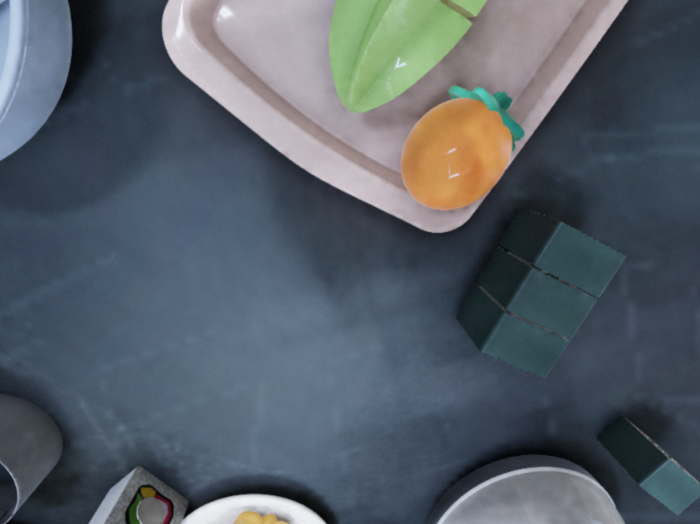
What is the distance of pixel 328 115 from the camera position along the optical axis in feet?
0.571

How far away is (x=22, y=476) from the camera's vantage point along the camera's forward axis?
18.9cm

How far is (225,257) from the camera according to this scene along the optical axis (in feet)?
0.633

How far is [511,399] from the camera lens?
226 millimetres

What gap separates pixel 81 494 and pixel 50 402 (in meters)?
0.060

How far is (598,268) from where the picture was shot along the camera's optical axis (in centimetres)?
16.5

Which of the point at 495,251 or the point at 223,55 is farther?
the point at 495,251

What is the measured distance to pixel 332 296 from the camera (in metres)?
0.202

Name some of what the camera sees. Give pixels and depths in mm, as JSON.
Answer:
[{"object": "tomato", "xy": [467, 141], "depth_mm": 143}, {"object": "dark green block", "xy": [507, 286], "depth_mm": 174}]

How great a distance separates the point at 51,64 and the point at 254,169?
0.076 metres

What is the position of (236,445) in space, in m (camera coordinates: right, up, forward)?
(-0.063, -0.102, 0.224)

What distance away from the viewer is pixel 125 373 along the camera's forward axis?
0.682 ft

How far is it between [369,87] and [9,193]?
162mm

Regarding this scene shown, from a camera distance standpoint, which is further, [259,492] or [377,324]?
[259,492]

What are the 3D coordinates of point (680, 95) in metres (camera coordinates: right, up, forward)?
(0.158, 0.080, 0.182)

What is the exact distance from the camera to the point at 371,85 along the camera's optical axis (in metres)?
0.146

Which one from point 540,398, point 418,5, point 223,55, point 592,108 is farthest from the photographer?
point 540,398

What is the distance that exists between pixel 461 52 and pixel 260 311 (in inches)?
5.98
